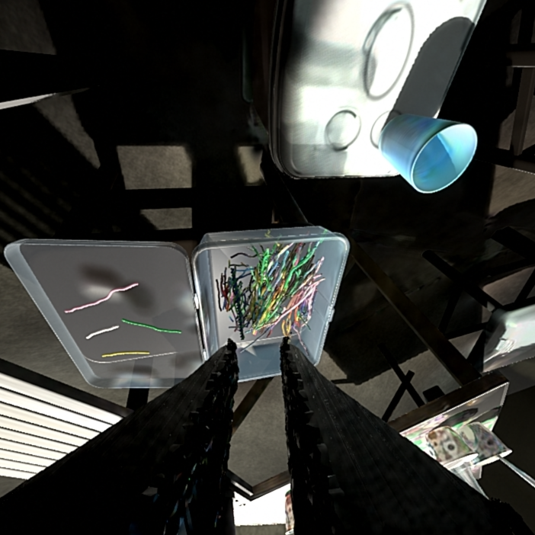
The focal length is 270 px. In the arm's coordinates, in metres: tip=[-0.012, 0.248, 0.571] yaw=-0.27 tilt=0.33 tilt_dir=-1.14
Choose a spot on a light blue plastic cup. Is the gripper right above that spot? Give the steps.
Light blue plastic cup: pixel (412, 152)
Spot straight below the gripper: (204, 120)
Gap right in the picture ≈ 0.207 m
Gap up in the picture ≈ 0.022 m (measured parallel to the ground, though from here the point appears below the landing spot)
Picture right, in the arm's axes = (cos(yaw), sin(yaw)) = (cos(-0.27), sin(-0.27)) = (0.964, -0.267)
Picture up, in the arm's axes = (-sin(yaw), cos(yaw)) = (0.267, 0.964)
Move = gap right × picture right + gap up × picture up = 0.207 × (0.964, -0.267) + 0.022 × (0.267, 0.964) = (0.205, -0.034) m
Target = tip + move = (-0.012, 0.248) + (0.205, -0.034) = (0.193, 0.214) m
Distance to move = √(0.205² + (-0.034)²) = 0.208 m
Lined up (within 0.02 m)? 0.208 ≥ 0.02, so no
